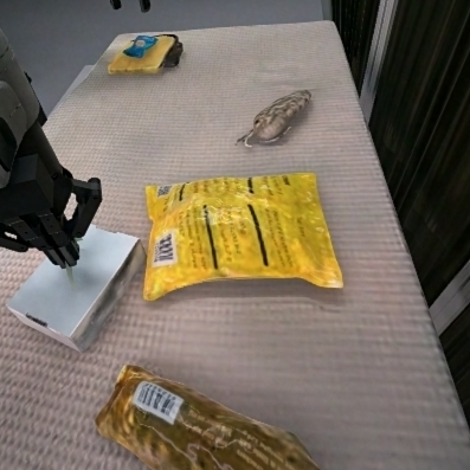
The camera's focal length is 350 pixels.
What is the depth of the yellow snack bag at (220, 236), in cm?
42.3
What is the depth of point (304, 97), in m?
0.609
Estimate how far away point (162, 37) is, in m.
0.852
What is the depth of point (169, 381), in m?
0.306
